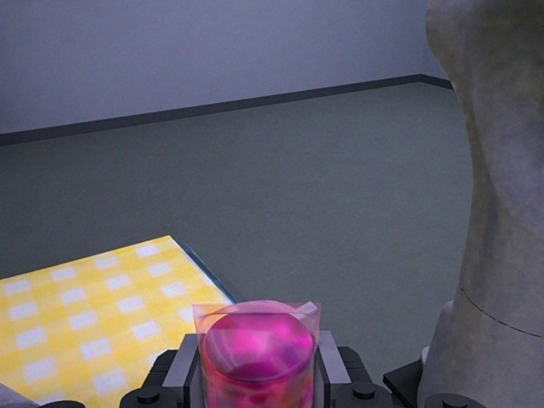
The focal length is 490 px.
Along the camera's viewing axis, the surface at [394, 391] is 18.3 inches out.
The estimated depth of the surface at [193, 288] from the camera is 24.2 inches.
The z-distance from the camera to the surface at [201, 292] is 23.9 inches.
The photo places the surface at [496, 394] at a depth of 14.2 inches.
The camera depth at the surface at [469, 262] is 14.2 inches.
